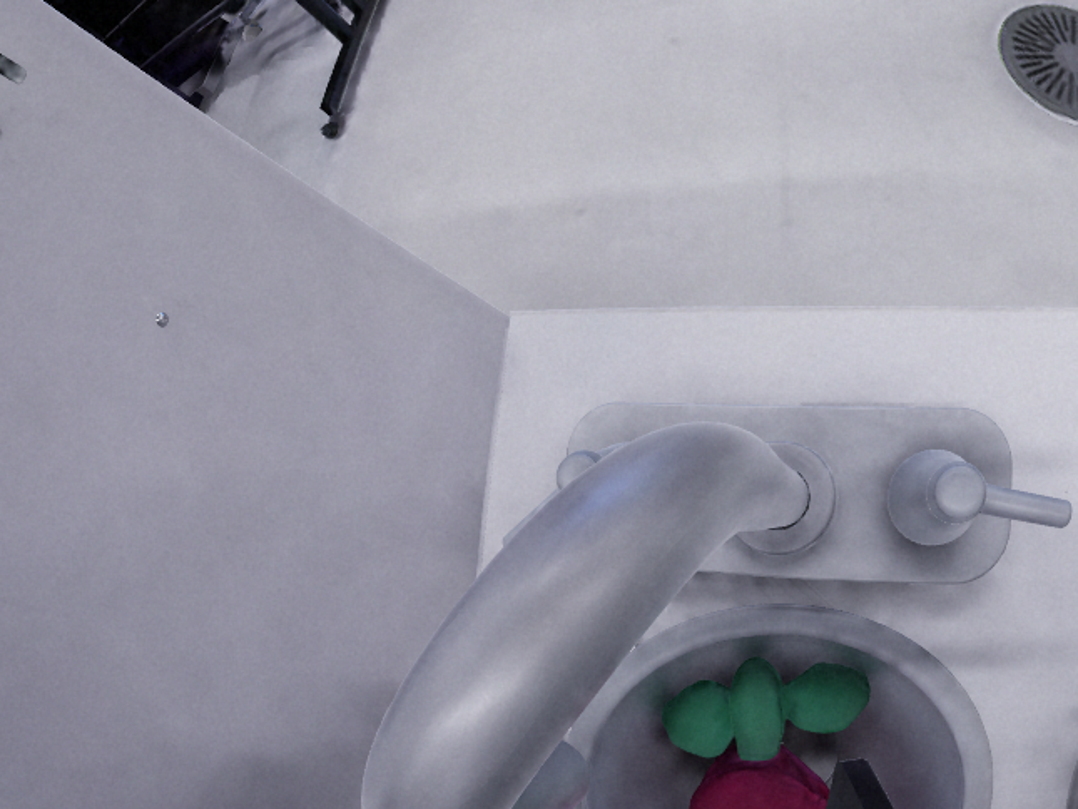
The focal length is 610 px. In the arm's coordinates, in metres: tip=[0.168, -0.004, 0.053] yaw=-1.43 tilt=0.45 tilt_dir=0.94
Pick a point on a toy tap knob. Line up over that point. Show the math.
Toy tap knob: at (948, 495)
Going straight down, the gripper lands at: (730, 659)
Gap right in the image ~ 0.072 m
Gap up in the image ~ 0.062 m
Image right, in the arm's axes = (cos(yaw), sin(yaw)) = (cos(-1.43), sin(-1.43)) = (0.140, -0.990)
Image up, in the arm's axes = (-sin(yaw), cos(yaw)) = (0.990, 0.140)
Move = gap right * image right + gap up * image up = 0.072 * (0.140, -0.990) + 0.062 * (0.990, 0.140) = (0.071, -0.063) m
Goal = tip + move = (0.168, -0.004) + (0.071, -0.063) = (0.239, -0.067) m
Distance to move = sqrt(0.071**2 + (-0.063)**2) = 0.095 m
Lined up already (within 0.02 m)? 0.095 >= 0.02, so no
